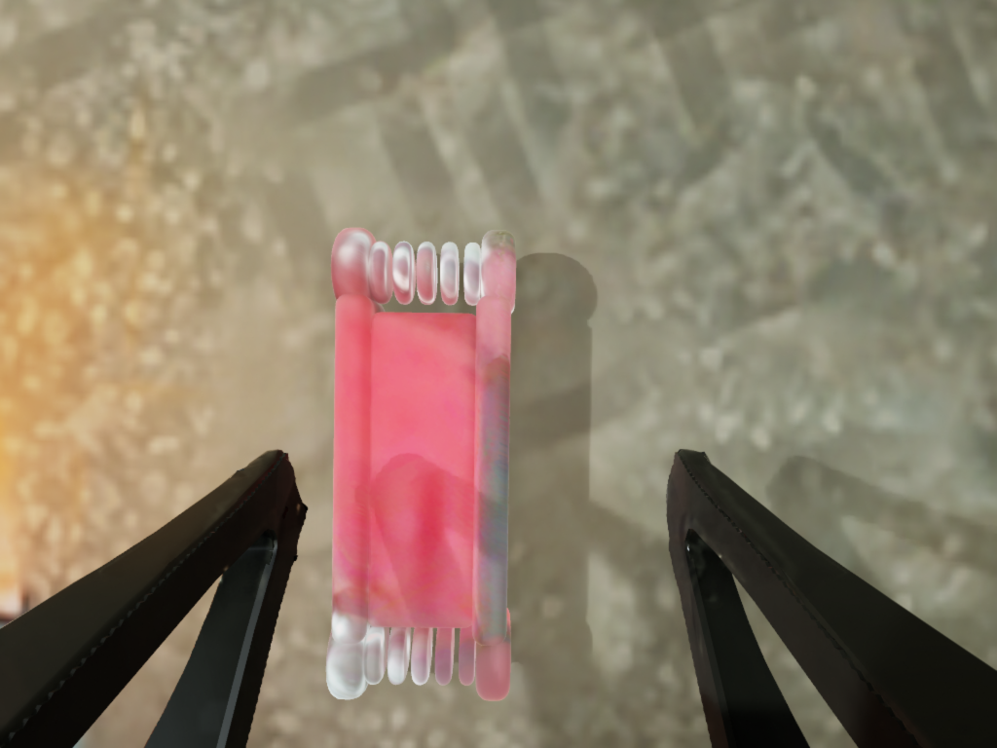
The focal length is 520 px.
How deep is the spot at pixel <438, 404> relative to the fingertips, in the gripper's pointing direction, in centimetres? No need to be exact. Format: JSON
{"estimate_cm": 2}
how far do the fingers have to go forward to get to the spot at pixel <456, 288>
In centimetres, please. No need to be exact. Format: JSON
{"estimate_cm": 4}
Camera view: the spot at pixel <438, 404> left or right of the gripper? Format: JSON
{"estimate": "left"}
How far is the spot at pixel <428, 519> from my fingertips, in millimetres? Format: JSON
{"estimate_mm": 26}
